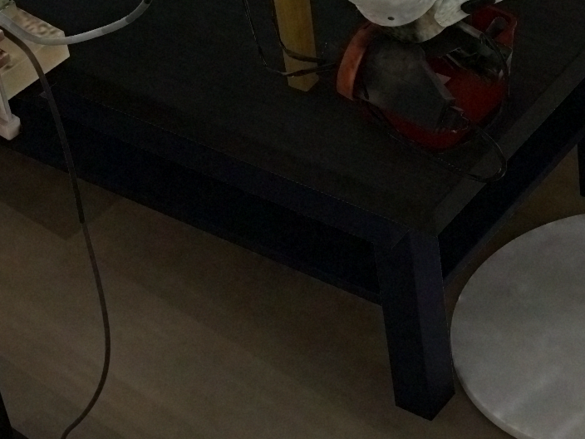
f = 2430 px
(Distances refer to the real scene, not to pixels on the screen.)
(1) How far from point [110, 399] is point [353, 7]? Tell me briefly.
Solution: ~0.55 m
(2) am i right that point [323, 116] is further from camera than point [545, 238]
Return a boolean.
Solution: false
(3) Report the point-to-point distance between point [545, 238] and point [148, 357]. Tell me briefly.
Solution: Roughly 0.49 m in a straight line.
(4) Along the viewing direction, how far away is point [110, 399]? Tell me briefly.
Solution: That's 2.81 m.
